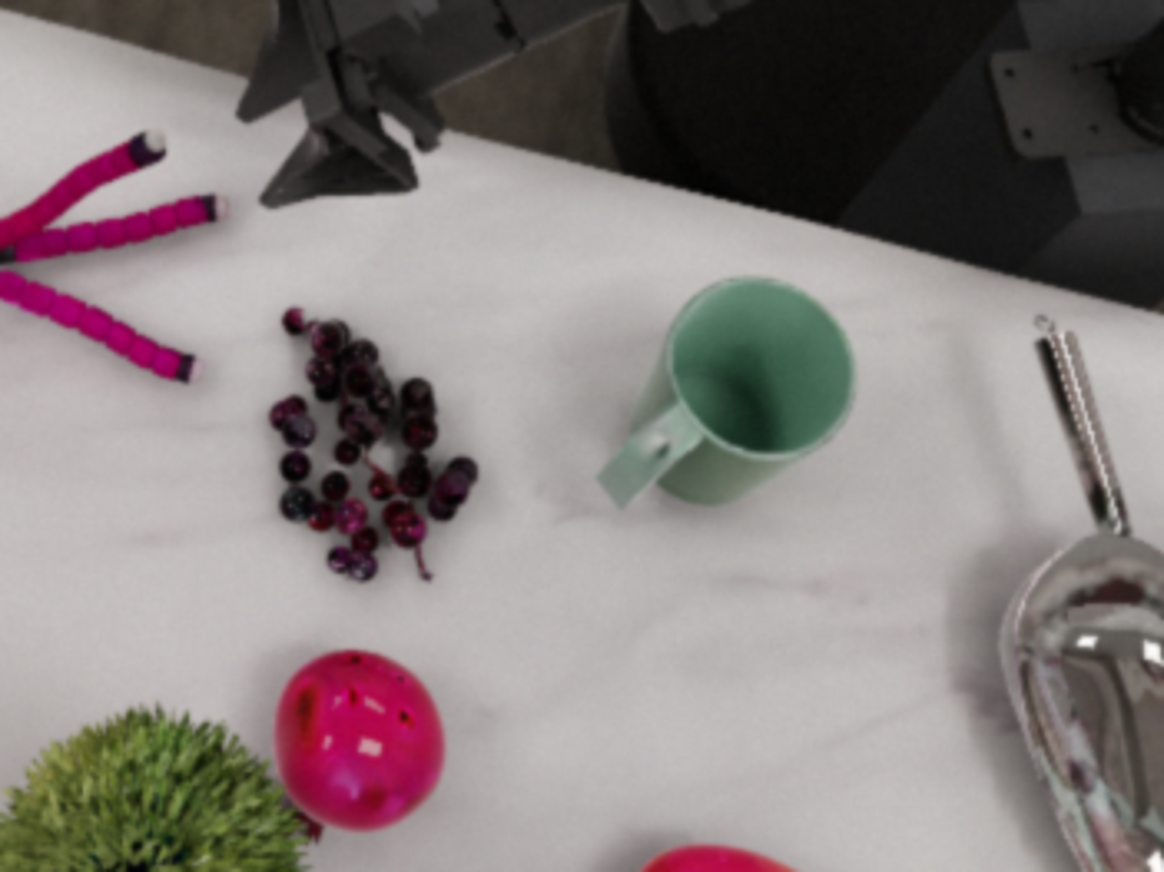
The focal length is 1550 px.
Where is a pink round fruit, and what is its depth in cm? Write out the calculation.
Position in the image: (343, 737)
Endpoints: (339, 650), (377, 831)
Size in the image = √((377 - 339)² + (831 - 650)²) = 185 px
Actual size ≈ 7.7 cm
Depth = focal length × actual size / size in the image = 1550 × 7.7 / 185 = 64.5 cm
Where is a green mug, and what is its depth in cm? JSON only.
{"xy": [767, 409], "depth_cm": 79.2}
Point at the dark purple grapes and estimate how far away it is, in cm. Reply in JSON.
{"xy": [416, 389], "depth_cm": 75.6}
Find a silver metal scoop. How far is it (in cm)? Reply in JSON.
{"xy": [1132, 678], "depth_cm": 75.8}
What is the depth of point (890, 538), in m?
0.785
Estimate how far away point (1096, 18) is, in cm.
92.2
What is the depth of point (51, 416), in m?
0.778
